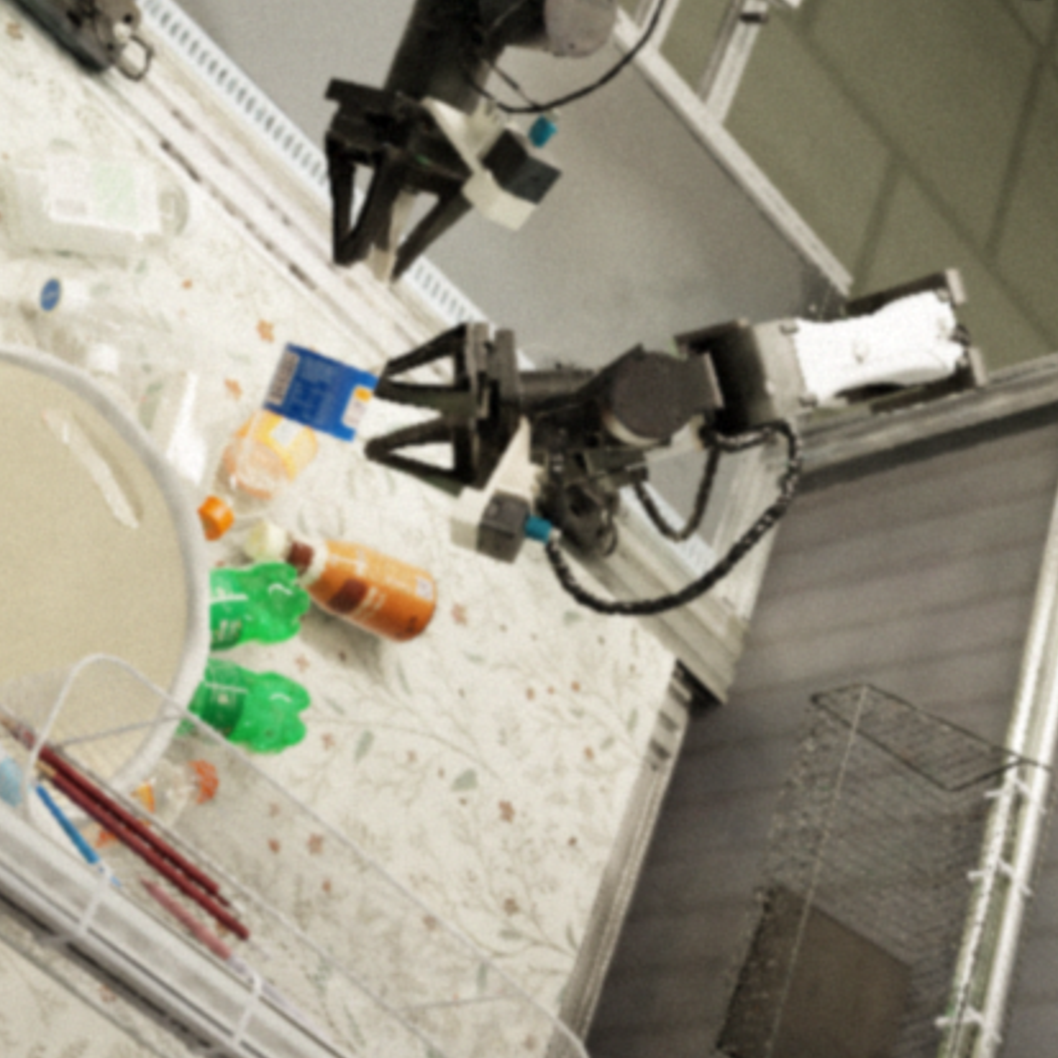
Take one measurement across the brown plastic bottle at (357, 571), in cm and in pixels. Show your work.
Real span ≈ 5.8 cm
Edges: (340, 616), (368, 546)
Span in the image = √((368 - 340)² + (616 - 546)²) = 75 px
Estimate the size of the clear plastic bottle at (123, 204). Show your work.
Real span ≈ 14.2 cm
Edges: (5, 193), (189, 211)
Span in the image = √((189 - 5)² + (211 - 193)²) = 185 px
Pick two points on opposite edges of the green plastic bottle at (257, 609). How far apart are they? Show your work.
Real span ≈ 6.0 cm
Edges: (252, 564), (262, 645)
Span in the image = √((262 - 252)² + (645 - 564)²) = 82 px
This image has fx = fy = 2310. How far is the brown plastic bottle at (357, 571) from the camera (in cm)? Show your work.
Distance from the camera = focal length · real span / span in the image = 2310 · 5.8 / 75 = 178.6 cm
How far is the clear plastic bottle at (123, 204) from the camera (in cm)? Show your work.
Distance from the camera = focal length · real span / span in the image = 2310 · 14.2 / 185 = 177.3 cm
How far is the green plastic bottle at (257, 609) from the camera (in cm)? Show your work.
Distance from the camera = focal length · real span / span in the image = 2310 · 6.0 / 82 = 169.0 cm
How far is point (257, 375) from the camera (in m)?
1.816
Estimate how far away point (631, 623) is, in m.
2.076
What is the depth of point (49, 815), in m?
1.134
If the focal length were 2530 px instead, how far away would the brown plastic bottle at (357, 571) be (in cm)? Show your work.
Distance from the camera = focal length · real span / span in the image = 2530 · 5.8 / 75 = 195.7 cm
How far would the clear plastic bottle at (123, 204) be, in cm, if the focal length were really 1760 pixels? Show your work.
Distance from the camera = focal length · real span / span in the image = 1760 · 14.2 / 185 = 135.1 cm
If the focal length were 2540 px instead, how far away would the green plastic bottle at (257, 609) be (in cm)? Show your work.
Distance from the camera = focal length · real span / span in the image = 2540 · 6.0 / 82 = 185.9 cm
